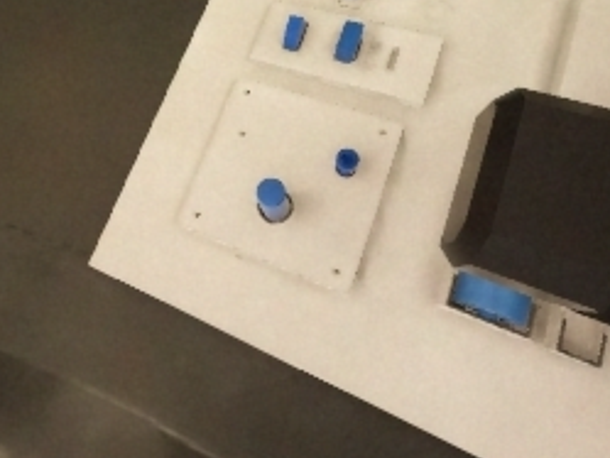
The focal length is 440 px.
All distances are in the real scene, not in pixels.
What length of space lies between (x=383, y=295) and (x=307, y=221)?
2.28 inches

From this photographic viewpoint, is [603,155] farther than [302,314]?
No

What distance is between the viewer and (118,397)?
0.280 meters

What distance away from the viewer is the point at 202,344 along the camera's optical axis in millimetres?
286

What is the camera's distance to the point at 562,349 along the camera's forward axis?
28.6cm

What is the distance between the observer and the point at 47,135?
29.9cm

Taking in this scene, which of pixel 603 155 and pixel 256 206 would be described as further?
pixel 256 206

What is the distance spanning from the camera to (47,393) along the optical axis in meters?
0.279

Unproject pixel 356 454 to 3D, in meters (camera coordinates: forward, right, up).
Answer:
(0.282, 0.019, -0.116)

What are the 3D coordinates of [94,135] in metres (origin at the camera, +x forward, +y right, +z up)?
(0.300, -0.160, 0.069)

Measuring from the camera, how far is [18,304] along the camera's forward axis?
28.4cm

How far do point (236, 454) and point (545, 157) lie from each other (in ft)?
0.740

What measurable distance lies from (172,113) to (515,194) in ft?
0.736

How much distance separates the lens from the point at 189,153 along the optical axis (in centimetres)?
29.4

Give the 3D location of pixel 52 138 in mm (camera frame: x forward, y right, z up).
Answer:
(299, -195, 68)

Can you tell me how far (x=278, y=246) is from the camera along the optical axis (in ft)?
0.917

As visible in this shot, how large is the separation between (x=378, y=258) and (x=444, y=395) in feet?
0.243

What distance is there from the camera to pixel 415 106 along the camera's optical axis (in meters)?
0.299

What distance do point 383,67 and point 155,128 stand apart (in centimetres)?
16.0

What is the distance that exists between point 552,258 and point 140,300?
227mm
